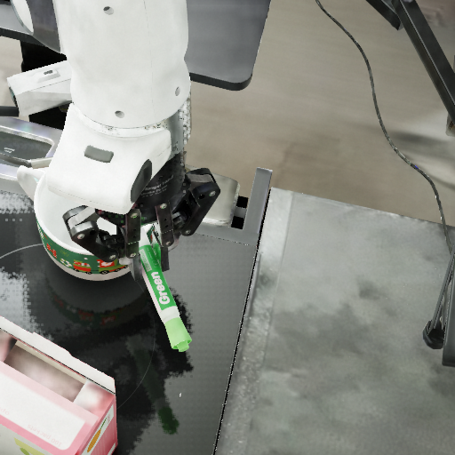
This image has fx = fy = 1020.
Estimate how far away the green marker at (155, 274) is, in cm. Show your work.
True size: about 1.8 cm
Opposite edges: (144, 279), (162, 272)
Size in pixels = sqrt((162 - 144)^2 + (279 - 272)^2) = 19 px
Distance = focal length * true size / size in pixels = 1020 * 1.8 / 19 = 96.6 cm
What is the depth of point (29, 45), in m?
1.40
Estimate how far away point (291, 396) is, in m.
1.02
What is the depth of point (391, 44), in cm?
243.3
